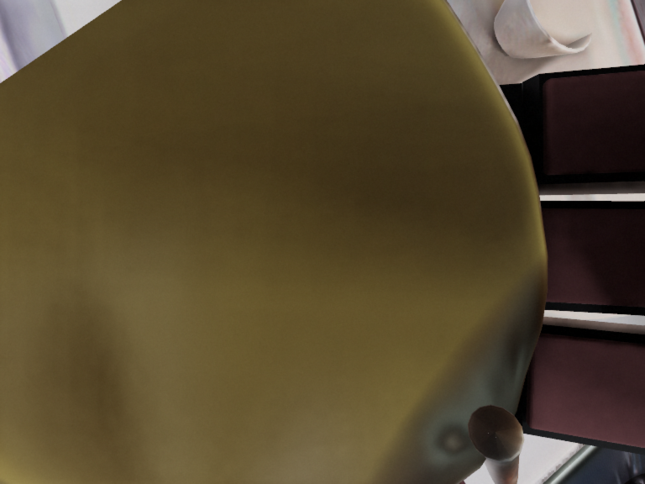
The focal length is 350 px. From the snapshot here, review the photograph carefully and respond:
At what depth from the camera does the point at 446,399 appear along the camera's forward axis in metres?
0.080

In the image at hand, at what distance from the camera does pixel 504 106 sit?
7.9 centimetres

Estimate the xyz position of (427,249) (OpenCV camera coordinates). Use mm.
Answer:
(23, 2, 77)

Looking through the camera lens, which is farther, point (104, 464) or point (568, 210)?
point (568, 210)

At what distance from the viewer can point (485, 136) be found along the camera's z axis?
3.10 inches

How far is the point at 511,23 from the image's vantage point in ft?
0.743

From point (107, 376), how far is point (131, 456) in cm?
1.3

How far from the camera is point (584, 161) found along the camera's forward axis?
0.278 ft

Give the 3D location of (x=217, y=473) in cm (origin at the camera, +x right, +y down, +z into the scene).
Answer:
(-1.8, 3.9, 6.0)

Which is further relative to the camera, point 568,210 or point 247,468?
point 568,210

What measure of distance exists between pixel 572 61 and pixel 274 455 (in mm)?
294

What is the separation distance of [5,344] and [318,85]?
2.52 inches

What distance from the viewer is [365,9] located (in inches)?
2.69

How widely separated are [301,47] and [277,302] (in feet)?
0.154

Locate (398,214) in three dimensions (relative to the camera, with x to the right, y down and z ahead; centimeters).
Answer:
(1.6, -0.6, 7.4)

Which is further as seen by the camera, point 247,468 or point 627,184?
point 627,184

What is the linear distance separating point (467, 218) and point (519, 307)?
27 millimetres

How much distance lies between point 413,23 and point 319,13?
2.0cm

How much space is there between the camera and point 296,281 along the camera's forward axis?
6.7 cm

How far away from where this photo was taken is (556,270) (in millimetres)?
88

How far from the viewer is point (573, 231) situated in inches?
3.45
